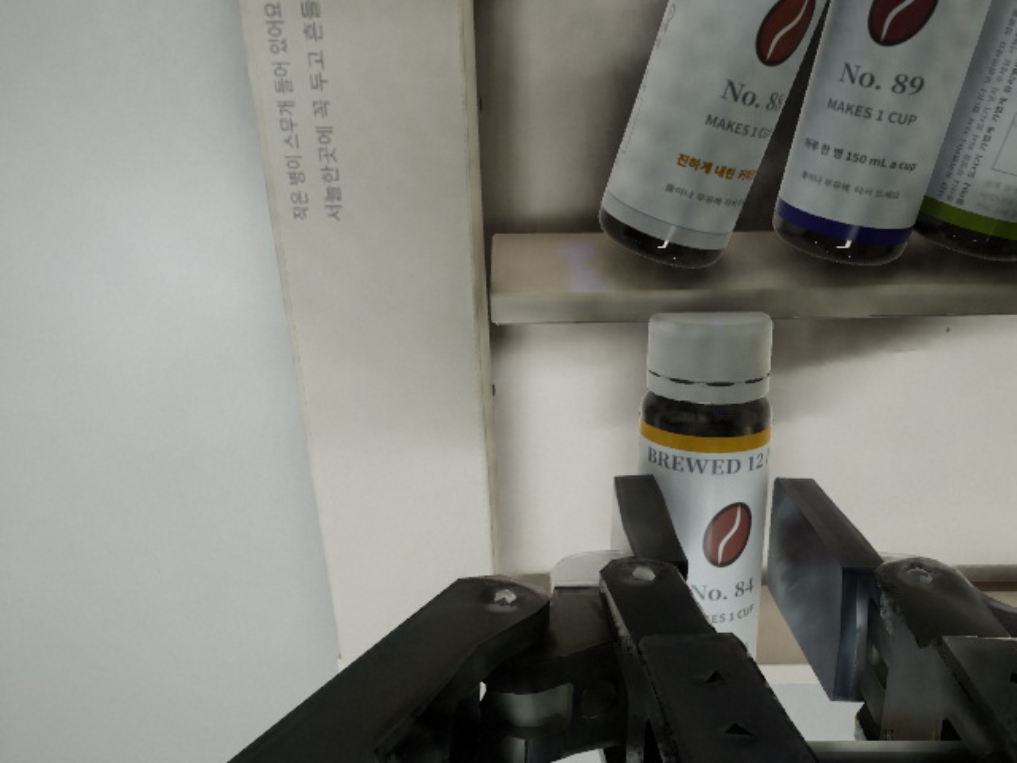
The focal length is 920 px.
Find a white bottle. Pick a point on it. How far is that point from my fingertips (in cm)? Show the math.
Where the fingertips would meet: at (706, 527), depth ≈ 16.7 cm
White bottle: at (870, 142), depth ≈ 14.8 cm
Ahead = object depth - fingertip depth = 14.8 - 16.7 = -1.9 cm
Right of the fingertips ≈ 2.2 cm
Down from the fingertips ≈ -6.5 cm
Straight-line distance = √(ahead² + right² + down²) = √((-1.9)² + 2.2² + (-6.5)²) = 7.1 cm
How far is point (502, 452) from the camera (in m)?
0.20
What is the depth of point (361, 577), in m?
0.19
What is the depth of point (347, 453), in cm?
17.6
